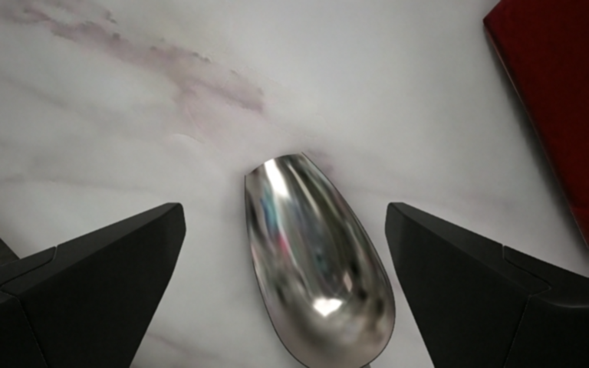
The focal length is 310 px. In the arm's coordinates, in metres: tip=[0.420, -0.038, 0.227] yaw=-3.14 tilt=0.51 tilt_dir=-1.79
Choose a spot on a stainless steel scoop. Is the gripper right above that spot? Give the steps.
Stainless steel scoop: pixel (314, 269)
Where the gripper would land: (265, 218)
Gap right in the picture ≈ 0.046 m
Gap up in the picture ≈ -0.046 m
Picture right, in the arm's axes = (cos(yaw), sin(yaw)) = (cos(-3.14), sin(-3.14)) = (-1.000, -0.002)
Picture up, in the arm's axes = (-sin(yaw), cos(yaw)) = (0.002, -1.000)
Move = gap right × picture right + gap up × picture up = 0.046 × (-1.000, -0.002) + (-0.046) × (0.002, -1.000) = (-0.046, 0.046) m
New position = tip + move = (0.420, -0.038) + (-0.046, 0.046) = (0.374, 0.008) m
Distance to move = √((-0.046)² + 0.046²) = 0.065 m
Lined up (within 0.02 m)? 0.065 ≥ 0.02, so no
